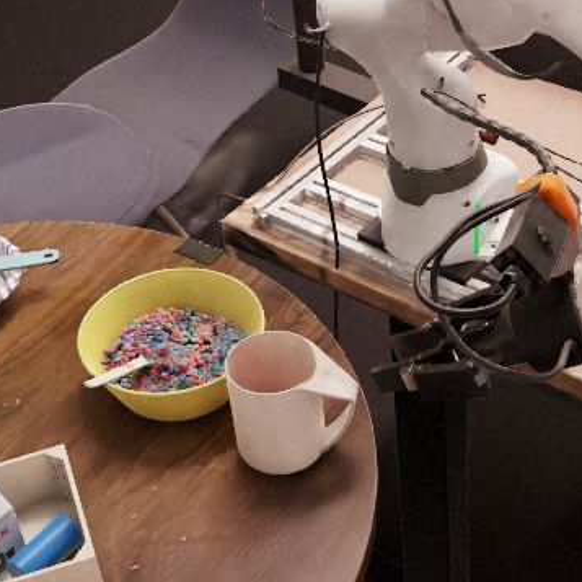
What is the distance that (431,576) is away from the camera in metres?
2.090

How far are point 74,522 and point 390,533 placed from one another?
1409mm

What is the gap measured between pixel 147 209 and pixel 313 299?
554 mm

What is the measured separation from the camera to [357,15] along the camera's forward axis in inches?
58.58

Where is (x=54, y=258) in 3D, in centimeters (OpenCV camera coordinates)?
(-24.6, -3.4, 136.8)

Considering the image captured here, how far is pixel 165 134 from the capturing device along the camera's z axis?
277.0 centimetres

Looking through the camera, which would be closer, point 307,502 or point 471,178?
point 307,502

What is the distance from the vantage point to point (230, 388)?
1.120 metres

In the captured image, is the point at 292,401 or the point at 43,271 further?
the point at 43,271

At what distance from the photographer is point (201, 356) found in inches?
48.00

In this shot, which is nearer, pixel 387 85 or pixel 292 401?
pixel 292 401

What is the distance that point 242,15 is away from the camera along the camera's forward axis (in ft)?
9.248

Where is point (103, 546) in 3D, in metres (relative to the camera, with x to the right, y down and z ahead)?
(-0.159, 0.216, 1.121)

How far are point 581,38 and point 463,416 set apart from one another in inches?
34.99

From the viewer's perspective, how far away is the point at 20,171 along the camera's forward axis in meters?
2.689

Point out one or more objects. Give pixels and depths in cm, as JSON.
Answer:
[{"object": "colorful pebbles", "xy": [178, 349], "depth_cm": 126.3}, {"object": "white pitcher cup", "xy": [276, 400], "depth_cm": 109.9}]

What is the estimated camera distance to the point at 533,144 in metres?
1.020

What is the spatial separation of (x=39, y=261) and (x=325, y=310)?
1.647 metres
